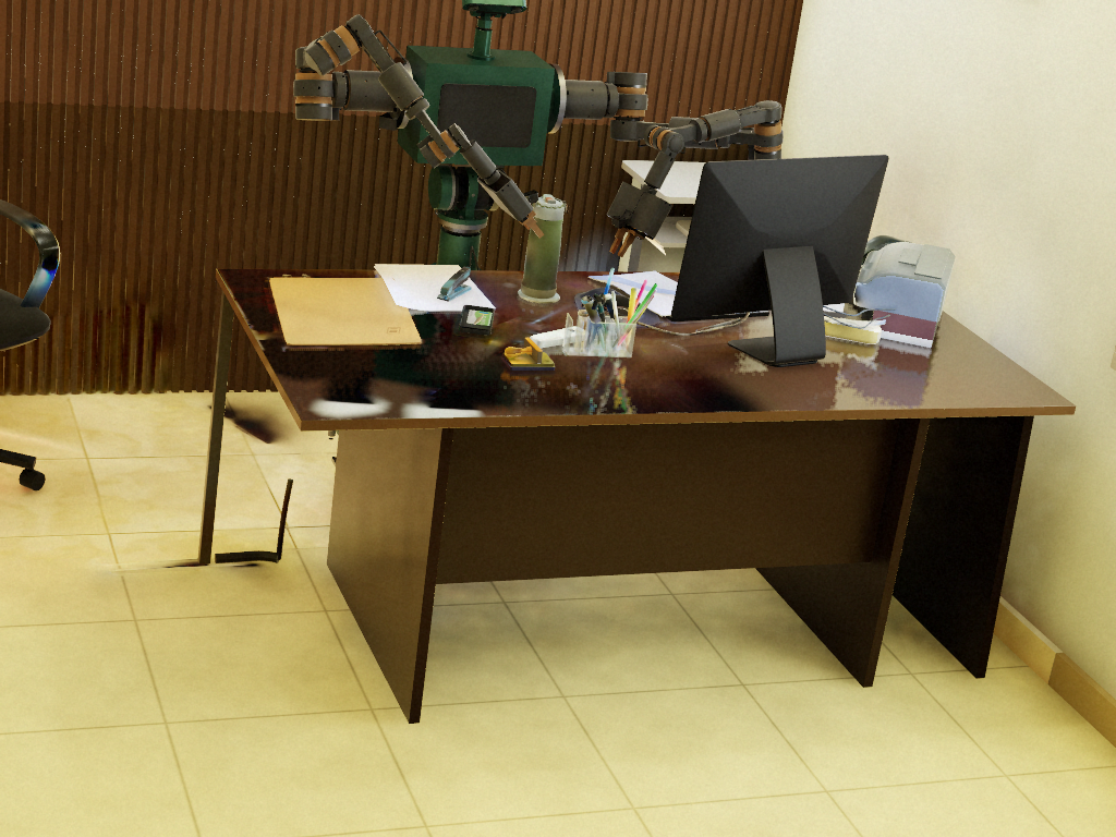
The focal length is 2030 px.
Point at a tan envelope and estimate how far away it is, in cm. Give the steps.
Pixel: (361, 317)
Edges: (277, 311), (409, 311)
Apparent size = 409 - 277 = 132 px
Physical size ≈ 29.8 cm
Distance from the camera = focal length × physical size / apparent size = 2030 × 29.8 / 132 = 458.3 cm
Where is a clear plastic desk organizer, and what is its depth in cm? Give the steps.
Pixel: (602, 336)
Edges: (564, 334), (634, 338)
Apparent size = √((634 - 564)² + (338 - 334)²) = 70 px
Physical size ≈ 15.4 cm
Distance from the camera = focal length × physical size / apparent size = 2030 × 15.4 / 70 = 446.6 cm
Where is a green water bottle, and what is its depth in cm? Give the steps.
Pixel: (541, 287)
Edges: (537, 298), (545, 220)
Apparent size = √((545 - 537)² + (298 - 220)²) = 78 px
Physical size ≈ 18.9 cm
Distance from the camera = focal length × physical size / apparent size = 2030 × 18.9 / 78 = 491.9 cm
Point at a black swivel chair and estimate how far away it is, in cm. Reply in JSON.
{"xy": [16, 332], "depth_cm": 497.3}
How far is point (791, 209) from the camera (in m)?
4.53
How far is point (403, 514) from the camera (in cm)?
438.9
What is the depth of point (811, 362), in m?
4.61
